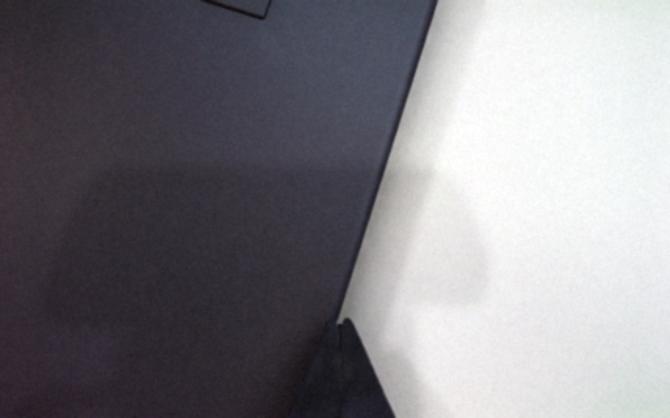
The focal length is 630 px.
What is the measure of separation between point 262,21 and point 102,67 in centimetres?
3.0

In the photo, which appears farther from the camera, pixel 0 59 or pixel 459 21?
pixel 459 21

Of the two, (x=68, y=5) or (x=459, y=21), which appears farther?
(x=459, y=21)

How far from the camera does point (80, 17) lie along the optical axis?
0.116 m

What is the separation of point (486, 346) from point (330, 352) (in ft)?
0.127

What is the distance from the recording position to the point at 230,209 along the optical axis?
11.1 cm

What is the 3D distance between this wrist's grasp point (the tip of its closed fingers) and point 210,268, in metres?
0.026

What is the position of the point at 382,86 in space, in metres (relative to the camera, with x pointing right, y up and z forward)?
(0.009, 0.023, 0.116)

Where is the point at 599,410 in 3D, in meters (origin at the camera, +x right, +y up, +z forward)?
(0.050, -0.039, 0.120)

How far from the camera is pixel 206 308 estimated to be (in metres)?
0.108

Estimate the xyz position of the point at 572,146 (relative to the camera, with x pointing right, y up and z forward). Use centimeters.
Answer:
(4.9, 1.3, 13.1)

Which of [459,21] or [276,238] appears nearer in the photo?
[276,238]

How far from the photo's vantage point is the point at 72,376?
10.5 centimetres

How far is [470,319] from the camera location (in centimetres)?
12.4

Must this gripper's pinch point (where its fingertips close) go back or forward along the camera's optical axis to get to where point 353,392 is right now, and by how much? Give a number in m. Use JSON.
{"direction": "back", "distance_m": 0.017}

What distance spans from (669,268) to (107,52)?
0.380 feet

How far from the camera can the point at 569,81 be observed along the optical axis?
0.439ft

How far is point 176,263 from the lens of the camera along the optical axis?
109mm

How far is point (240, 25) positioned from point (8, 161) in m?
0.048

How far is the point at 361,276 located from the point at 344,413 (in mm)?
41

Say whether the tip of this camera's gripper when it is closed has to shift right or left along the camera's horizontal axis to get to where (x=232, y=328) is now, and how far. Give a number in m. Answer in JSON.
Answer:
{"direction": "left", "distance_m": 0.019}

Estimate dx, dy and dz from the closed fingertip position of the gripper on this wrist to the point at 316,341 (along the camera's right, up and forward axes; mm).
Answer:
(-4, 1, -1)

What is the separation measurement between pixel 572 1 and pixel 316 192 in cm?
7.4

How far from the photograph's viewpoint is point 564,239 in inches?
5.00

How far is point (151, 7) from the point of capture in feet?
0.384
